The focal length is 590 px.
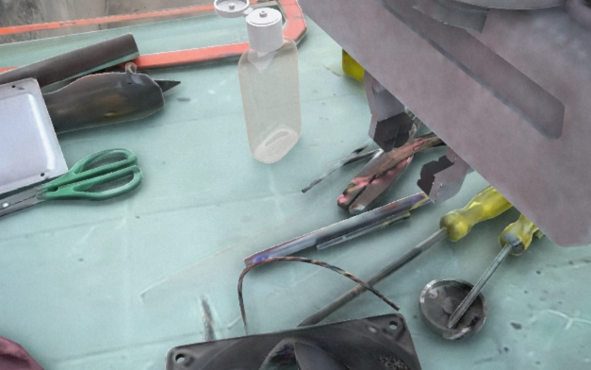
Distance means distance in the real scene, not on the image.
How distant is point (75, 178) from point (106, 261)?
82 millimetres

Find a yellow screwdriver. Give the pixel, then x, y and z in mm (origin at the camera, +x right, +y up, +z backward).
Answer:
[488, 199], at (123, -9, -373)

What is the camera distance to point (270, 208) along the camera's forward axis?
404 millimetres

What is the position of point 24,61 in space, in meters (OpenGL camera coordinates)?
(-0.255, 0.116, -0.555)

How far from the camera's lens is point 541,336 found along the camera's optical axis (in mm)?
324

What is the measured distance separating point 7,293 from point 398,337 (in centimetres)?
24.2

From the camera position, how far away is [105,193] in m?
0.414

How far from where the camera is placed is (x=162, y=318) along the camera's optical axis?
34.6cm

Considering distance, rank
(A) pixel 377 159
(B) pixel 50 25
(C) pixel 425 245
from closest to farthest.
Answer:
1. (C) pixel 425 245
2. (A) pixel 377 159
3. (B) pixel 50 25

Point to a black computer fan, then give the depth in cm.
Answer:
[336, 349], 29.8 cm

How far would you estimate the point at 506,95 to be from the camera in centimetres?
22.3

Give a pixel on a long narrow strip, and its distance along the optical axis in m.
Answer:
(411, 203), 0.388 m

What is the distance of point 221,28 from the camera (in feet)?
1.898

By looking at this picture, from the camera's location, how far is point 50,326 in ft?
1.135

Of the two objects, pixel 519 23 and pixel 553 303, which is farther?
pixel 553 303

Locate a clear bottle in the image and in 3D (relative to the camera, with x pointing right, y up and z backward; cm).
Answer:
(274, 75), at (-1.4, 7.1, -38.4)

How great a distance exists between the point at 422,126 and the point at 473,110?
0.222 meters

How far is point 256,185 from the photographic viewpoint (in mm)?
421

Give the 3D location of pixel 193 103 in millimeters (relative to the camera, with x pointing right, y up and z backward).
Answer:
(-85, 68, -494)

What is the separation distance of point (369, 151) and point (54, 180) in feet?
0.758

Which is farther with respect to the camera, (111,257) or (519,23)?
(111,257)
